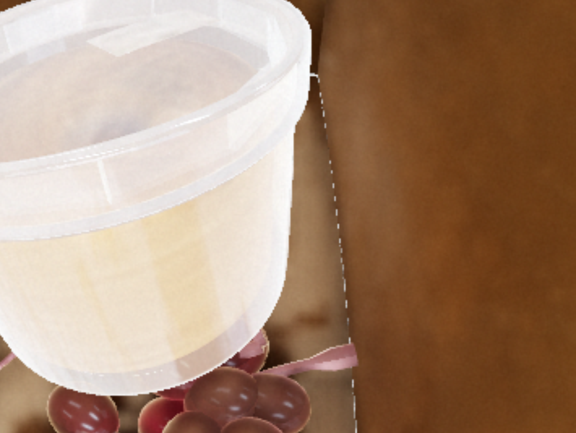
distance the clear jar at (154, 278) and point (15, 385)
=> 8.2 cm
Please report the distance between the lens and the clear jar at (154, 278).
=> 7.1 cm
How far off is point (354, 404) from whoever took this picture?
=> 14.0 cm
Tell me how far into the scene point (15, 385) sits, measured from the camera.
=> 11.5 cm
